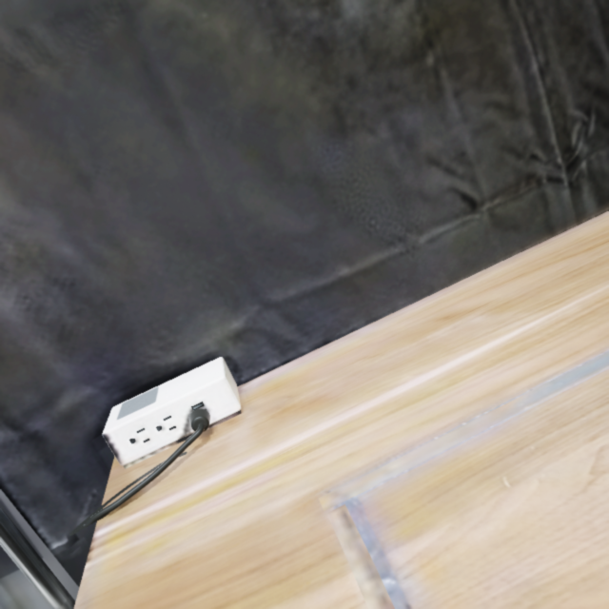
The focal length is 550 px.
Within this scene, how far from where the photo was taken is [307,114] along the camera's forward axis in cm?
58.7

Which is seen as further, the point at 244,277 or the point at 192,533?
the point at 244,277

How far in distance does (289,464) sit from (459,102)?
44.9 cm

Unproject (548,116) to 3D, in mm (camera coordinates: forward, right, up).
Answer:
(648, 289, 223)

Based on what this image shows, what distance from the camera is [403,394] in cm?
49.7

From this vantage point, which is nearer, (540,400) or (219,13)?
(540,400)

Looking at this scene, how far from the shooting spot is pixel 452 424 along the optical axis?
16.90 inches

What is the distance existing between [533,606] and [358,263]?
0.427m

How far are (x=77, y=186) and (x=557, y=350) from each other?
47.6 cm

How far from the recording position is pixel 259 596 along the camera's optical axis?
0.349 meters

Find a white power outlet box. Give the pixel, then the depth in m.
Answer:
(189, 416), 0.574 m

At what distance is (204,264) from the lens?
60.5 centimetres

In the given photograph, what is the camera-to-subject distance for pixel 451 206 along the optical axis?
655 millimetres

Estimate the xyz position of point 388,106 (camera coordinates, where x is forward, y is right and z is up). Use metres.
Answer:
(0.616, 0.095, 0.224)

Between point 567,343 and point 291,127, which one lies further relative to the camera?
point 291,127

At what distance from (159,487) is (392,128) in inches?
17.91

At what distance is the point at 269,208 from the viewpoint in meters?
0.604

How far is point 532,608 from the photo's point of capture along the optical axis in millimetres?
272
